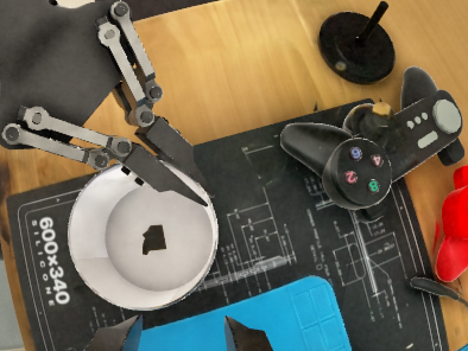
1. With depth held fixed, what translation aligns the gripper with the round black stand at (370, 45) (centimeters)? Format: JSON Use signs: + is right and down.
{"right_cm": 17.3, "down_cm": -19.1}
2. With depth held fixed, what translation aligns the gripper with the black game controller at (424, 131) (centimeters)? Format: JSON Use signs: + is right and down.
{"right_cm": 18.9, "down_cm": -10.3}
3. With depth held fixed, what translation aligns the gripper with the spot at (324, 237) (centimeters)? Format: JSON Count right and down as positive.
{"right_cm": 10.9, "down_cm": -2.0}
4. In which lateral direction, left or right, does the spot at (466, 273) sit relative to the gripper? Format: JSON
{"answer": "right"}
